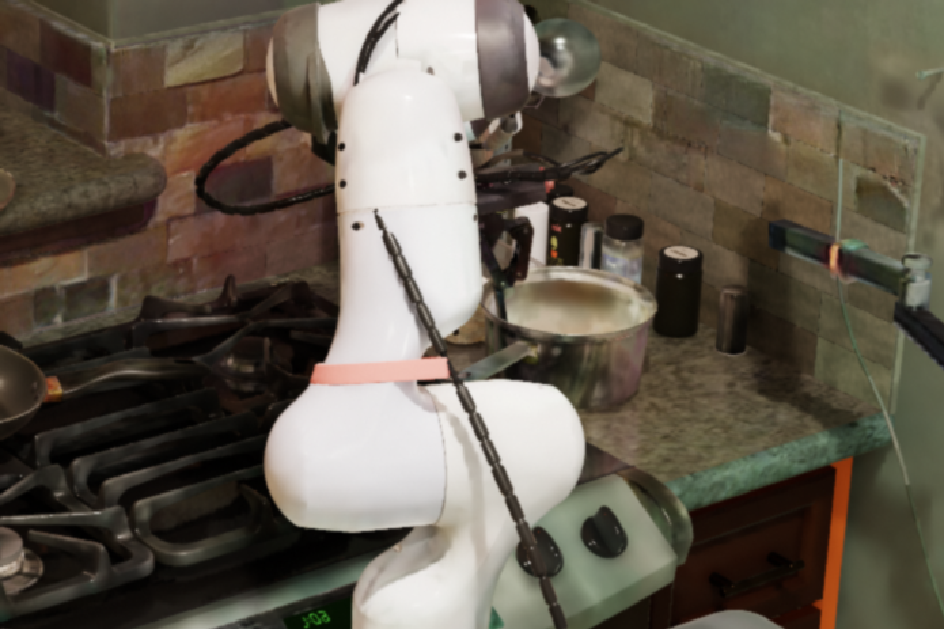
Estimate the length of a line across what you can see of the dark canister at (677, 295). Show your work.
Actual size ≈ 9.7 cm
Edge pixels: (674, 338), (681, 246)
Size in the image = √((681 − 674)² + (338 − 246)²) = 92 px
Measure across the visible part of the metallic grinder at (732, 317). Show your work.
Actual size ≈ 7.4 cm
Edge pixels: (730, 355), (735, 285)
Size in the image = √((735 − 730)² + (355 − 285)²) = 70 px
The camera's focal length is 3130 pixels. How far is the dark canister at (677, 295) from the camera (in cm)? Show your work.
Depth = focal length × actual size ÷ size in the image = 3130 × 9.7 ÷ 92 = 330.0 cm
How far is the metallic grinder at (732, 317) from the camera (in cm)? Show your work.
Depth = focal length × actual size ÷ size in the image = 3130 × 7.4 ÷ 70 = 330.9 cm
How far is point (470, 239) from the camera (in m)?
2.441
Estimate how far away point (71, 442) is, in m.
2.934
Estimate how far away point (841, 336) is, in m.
3.185
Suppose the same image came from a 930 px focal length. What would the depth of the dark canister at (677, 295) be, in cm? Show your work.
Depth = focal length × actual size ÷ size in the image = 930 × 9.7 ÷ 92 = 98.1 cm
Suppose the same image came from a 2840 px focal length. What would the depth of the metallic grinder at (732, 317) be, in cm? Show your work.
Depth = focal length × actual size ÷ size in the image = 2840 × 7.4 ÷ 70 = 300.2 cm
